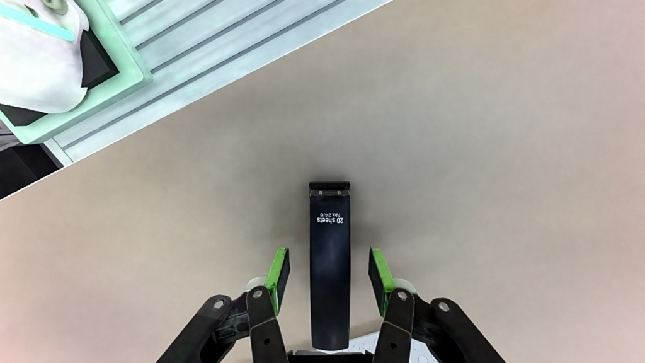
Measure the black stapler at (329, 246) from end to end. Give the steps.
Real size ~ 12.2 cm
Endpoints: (329, 181), (329, 351)
Apparent size = 351 - 181 = 170 px
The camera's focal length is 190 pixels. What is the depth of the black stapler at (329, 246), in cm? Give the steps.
Depth = focal length * real size / apparent size = 190 * 12.2 / 170 = 13.6 cm
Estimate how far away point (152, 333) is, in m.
0.222
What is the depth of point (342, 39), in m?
0.131
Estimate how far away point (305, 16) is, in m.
0.245
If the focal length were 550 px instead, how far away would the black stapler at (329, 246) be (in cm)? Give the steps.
Depth = focal length * real size / apparent size = 550 * 12.2 / 170 = 39.5 cm
